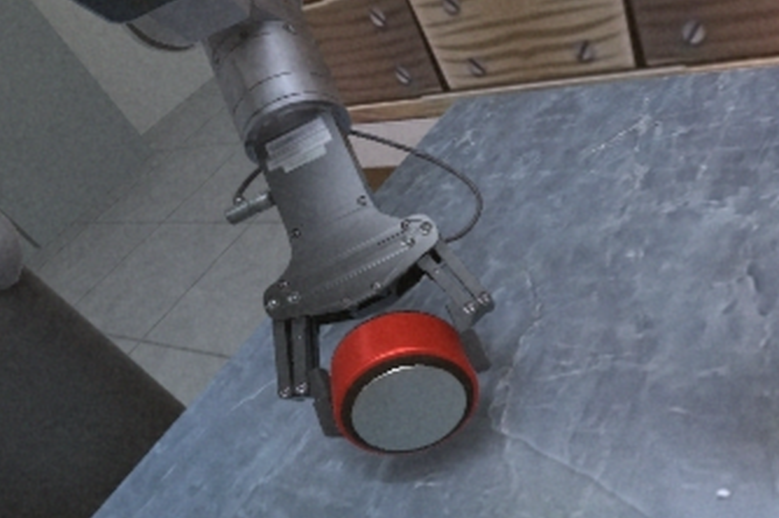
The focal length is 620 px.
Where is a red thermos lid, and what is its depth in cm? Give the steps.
Pixel: (404, 411)
Endpoints: (396, 310), (411, 454)
Size in pixels = sqrt((411 - 396)^2 + (454 - 310)^2) = 145 px
Real size ≈ 6.9 cm
Distance = focal length * real size / size in pixels = 620 * 6.9 / 145 = 29.5 cm
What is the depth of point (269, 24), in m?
0.310
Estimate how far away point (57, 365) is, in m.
0.405
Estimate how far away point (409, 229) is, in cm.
29.2
